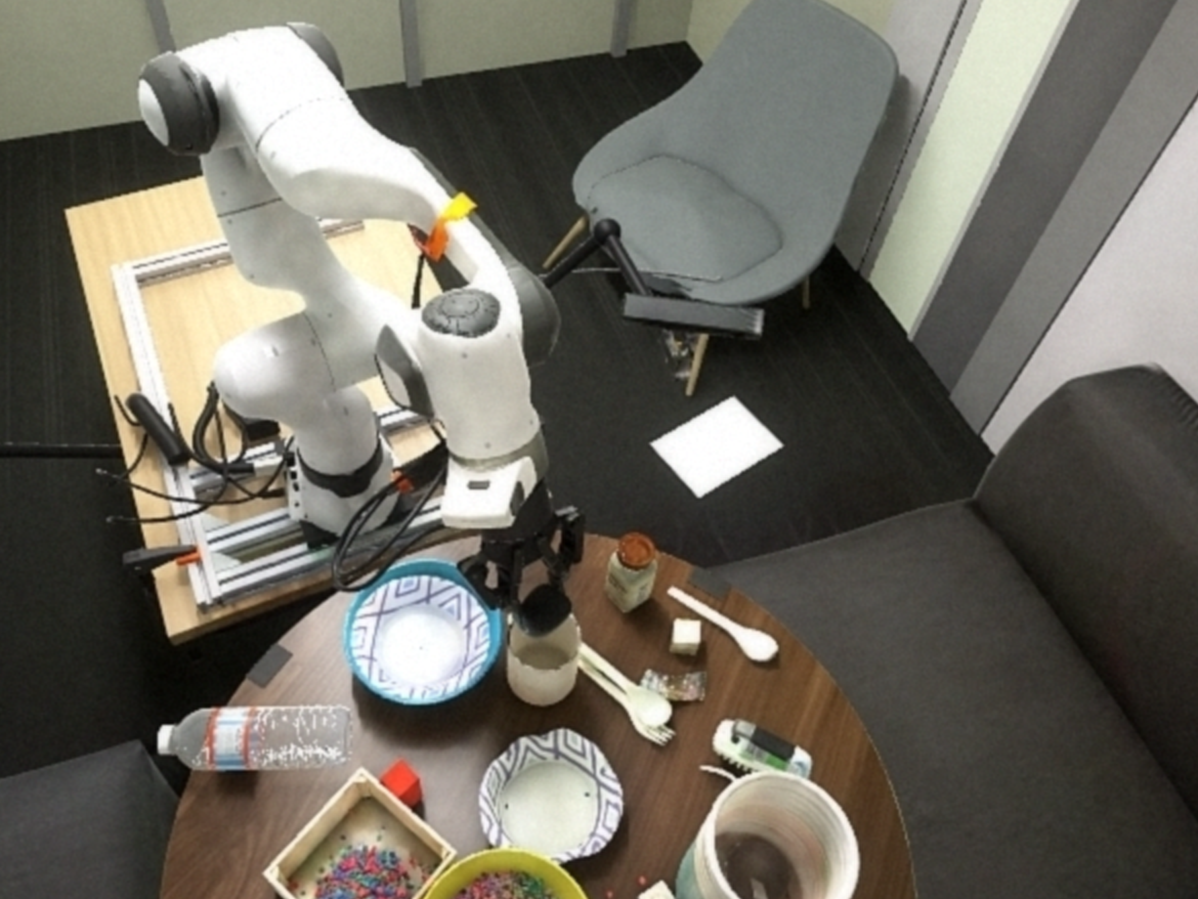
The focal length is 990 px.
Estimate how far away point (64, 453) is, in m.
1.533
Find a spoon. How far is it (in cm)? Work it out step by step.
Position in the image: (642, 697)
Edges: (597, 653), (665, 721)
Size in pixels = √((665 − 597)² + (721 − 653)²) = 96 px
Actual size ≈ 10.9 cm
Depth = focal length × actual size ÷ size in pixels = 990 × 10.9 ÷ 96 = 112.4 cm
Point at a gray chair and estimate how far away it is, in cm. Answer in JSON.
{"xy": [760, 224], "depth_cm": 274.5}
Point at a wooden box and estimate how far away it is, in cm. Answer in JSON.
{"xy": [363, 822], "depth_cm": 103.0}
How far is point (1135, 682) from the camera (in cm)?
179.0
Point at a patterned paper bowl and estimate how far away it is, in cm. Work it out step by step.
Position in the image: (551, 785)
Edges: (481, 815), (618, 781)
Size in pixels = √((618 − 481)² + (815 − 781)²) = 141 px
Actual size ≈ 14.6 cm
Depth = focal length × actual size ÷ size in pixels = 990 × 14.6 ÷ 141 = 102.5 cm
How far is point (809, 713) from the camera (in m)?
1.129
